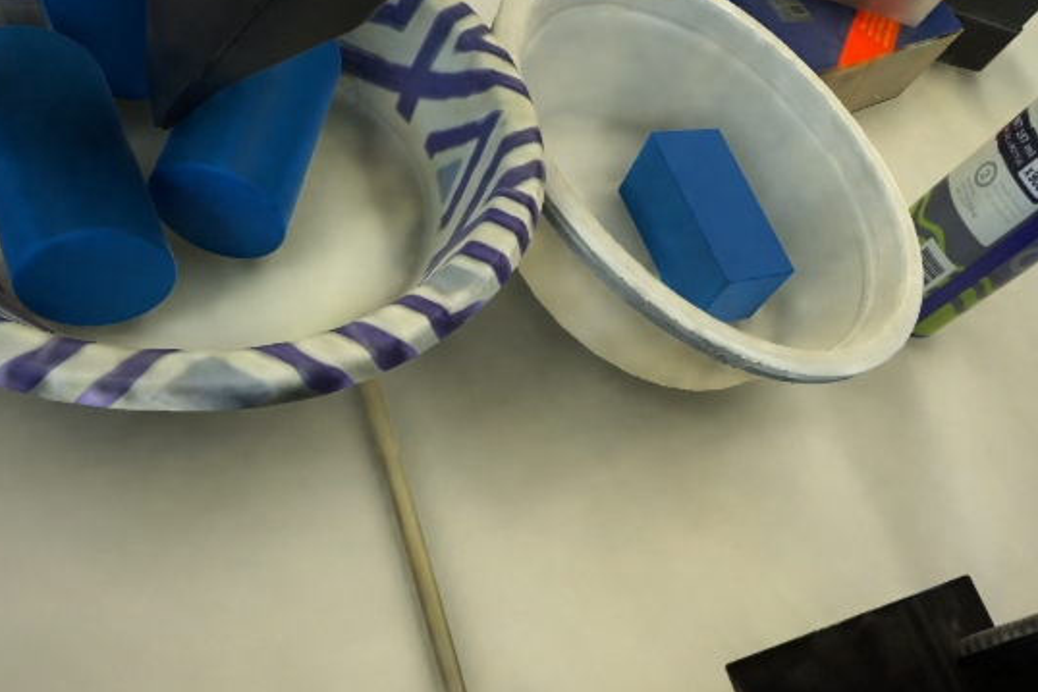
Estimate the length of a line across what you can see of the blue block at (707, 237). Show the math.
Real size ≈ 7.0 cm
Edge pixels: (652, 133), (750, 316)
Size in the image = √((750 - 652)² + (316 - 133)²) = 208 px
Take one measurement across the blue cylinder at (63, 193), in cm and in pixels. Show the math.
Real size ≈ 6.6 cm
Edge pixels: (1, 27), (112, 323)
Size in the image = √((112 - 1)² + (323 - 27)²) = 316 px
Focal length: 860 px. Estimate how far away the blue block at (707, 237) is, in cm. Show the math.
Depth = focal length · real size / size in the image = 860 · 7.0 / 208 = 28.9 cm
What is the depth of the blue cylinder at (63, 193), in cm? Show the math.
Depth = focal length · real size / size in the image = 860 · 6.6 / 316 = 18.0 cm
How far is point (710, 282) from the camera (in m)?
0.276
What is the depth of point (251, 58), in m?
0.164
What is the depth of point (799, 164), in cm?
31.3
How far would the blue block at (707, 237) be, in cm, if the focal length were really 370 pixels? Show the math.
Depth = focal length · real size / size in the image = 370 · 7.0 / 208 = 12.5 cm
